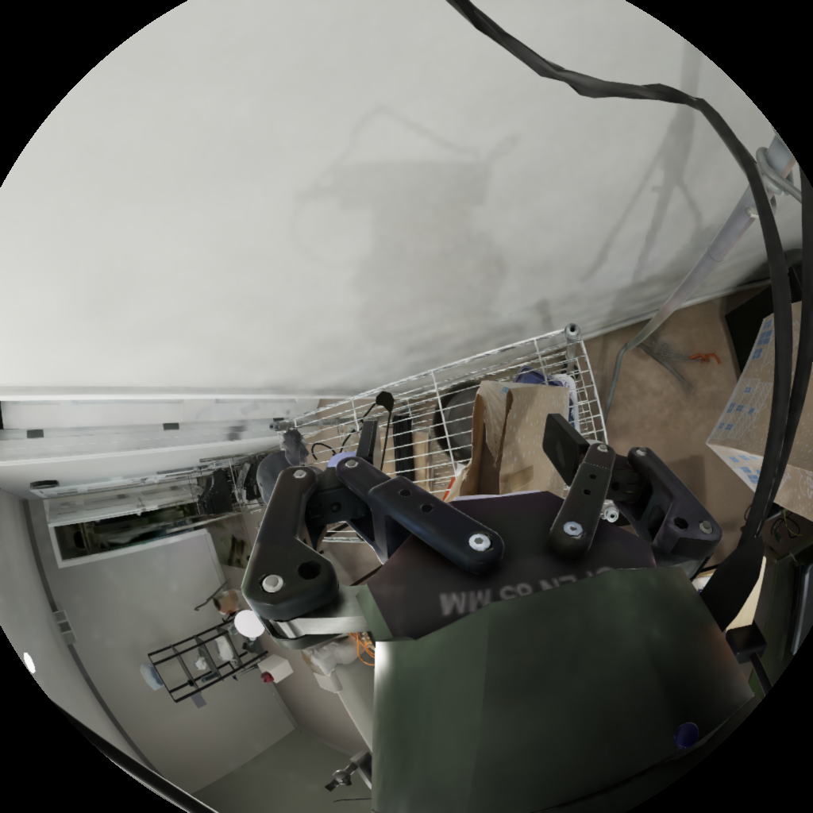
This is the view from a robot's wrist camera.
Which is nearer the gripper, the pole stand at <725, 239> or the spot at <380, 110>? The spot at <380, 110>.
How much must you move, and which ways, to put your fingers on the spot at <577, 135>, in centimetres? Right: 17.0 centimetres, up: 27.2 centimetres, forward: 18.0 centimetres.
fingertips—the spot at <256, 140> distance, in centimetres? About 28.8 centimetres.
